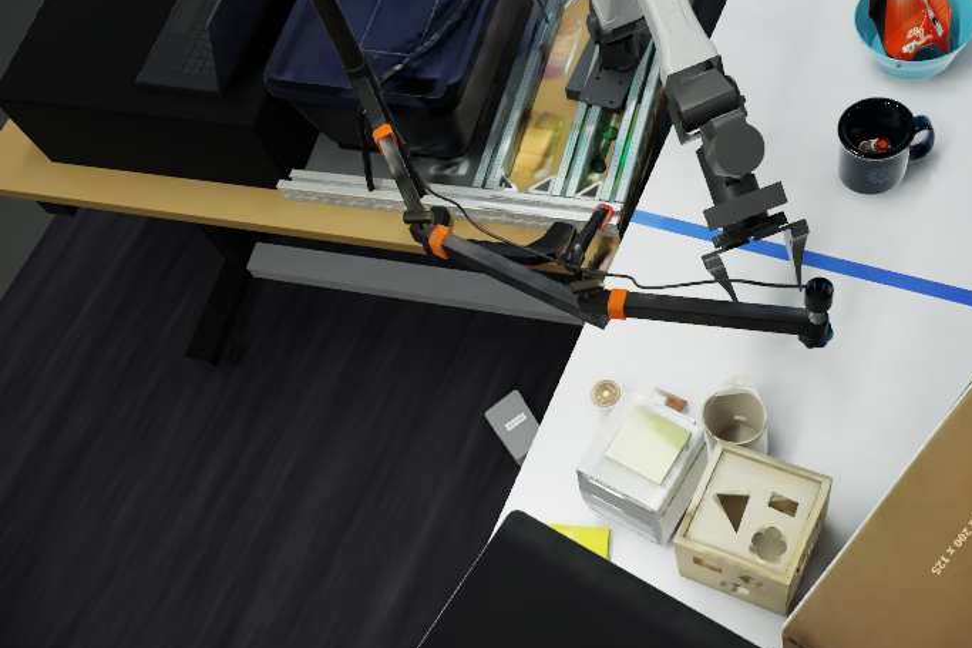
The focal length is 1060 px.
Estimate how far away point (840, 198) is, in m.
1.528
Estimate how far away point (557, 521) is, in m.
1.408
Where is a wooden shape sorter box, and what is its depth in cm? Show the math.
Position in the image: (770, 583)
Edge pixels: (691, 500), (812, 549)
Apparent size = sqrt((812 - 691)^2 + (549 - 500)^2) = 131 px
Actual size: about 15.9 cm
Depth = focal length * actual size / apparent size = 1060 * 15.9 / 131 = 128.7 cm
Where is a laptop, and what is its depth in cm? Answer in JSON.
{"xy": [178, 54], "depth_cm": 165.7}
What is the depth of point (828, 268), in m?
1.485
